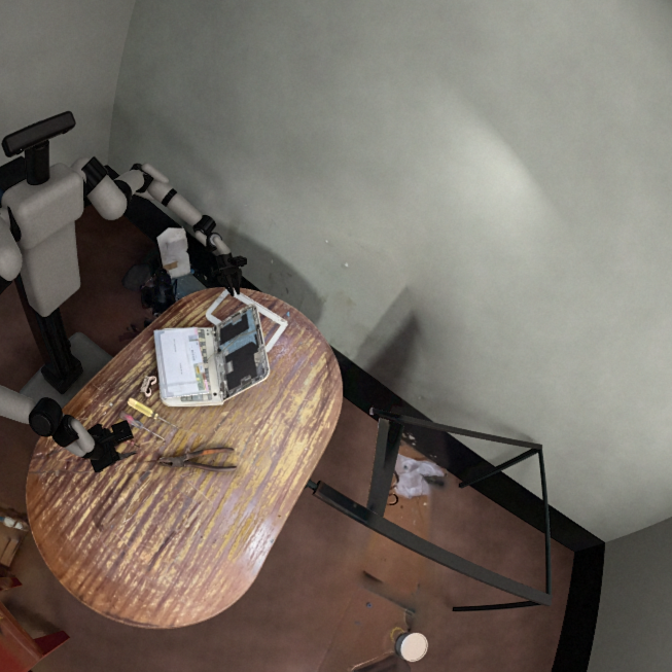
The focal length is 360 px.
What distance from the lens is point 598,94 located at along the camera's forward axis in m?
0.76

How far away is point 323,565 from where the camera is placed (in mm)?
1521

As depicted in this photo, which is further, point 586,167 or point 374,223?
point 374,223

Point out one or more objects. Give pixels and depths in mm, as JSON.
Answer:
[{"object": "white plastic bag", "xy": [404, 481], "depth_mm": 1961}, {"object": "white laptop", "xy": [238, 349], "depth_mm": 1059}, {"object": "pliers", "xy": [178, 463], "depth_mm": 868}, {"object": "screen panel", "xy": [186, 369], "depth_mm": 1023}, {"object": "blue pole", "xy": [5, 520], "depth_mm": 896}]

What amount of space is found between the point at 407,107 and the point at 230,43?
0.87m

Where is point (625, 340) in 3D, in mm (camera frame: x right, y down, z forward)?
(1185, 36, 1168)

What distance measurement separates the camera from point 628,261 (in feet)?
3.31

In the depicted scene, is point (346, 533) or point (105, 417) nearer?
point (105, 417)

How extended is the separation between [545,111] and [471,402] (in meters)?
1.37

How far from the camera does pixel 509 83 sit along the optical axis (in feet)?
2.91

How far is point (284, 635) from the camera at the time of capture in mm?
1238

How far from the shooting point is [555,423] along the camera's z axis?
5.134ft

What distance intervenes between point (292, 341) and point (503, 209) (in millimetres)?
898

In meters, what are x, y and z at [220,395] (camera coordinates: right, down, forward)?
(-0.337, 0.177, 1.024)

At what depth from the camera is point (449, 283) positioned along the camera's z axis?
1433 millimetres

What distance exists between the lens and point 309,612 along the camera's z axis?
1348mm

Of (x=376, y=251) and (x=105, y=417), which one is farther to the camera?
(x=376, y=251)

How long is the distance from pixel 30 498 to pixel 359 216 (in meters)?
1.50
